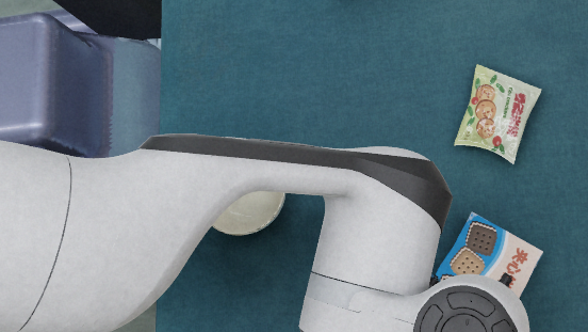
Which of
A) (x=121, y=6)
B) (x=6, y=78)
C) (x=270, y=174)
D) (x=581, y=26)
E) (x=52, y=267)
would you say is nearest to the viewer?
(x=52, y=267)

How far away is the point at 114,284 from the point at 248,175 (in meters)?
0.114

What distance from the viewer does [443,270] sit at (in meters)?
0.891

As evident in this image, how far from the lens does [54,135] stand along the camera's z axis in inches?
43.96

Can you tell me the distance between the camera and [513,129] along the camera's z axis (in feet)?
3.039

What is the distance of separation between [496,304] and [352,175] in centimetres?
13.9

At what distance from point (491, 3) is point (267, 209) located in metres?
0.419

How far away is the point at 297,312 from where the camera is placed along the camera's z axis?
97.7cm

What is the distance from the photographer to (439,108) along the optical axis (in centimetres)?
98.3

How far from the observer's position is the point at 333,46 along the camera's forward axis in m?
1.036

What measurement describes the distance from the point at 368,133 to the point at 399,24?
164 millimetres

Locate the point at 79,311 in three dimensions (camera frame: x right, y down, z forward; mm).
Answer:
(-122, 82, 439)

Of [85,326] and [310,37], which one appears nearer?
[85,326]

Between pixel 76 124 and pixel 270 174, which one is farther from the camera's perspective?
pixel 76 124

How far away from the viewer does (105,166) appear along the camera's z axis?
1.533 feet

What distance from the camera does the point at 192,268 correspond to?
102.3 cm

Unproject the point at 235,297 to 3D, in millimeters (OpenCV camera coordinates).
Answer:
(-76, 173, 1001)
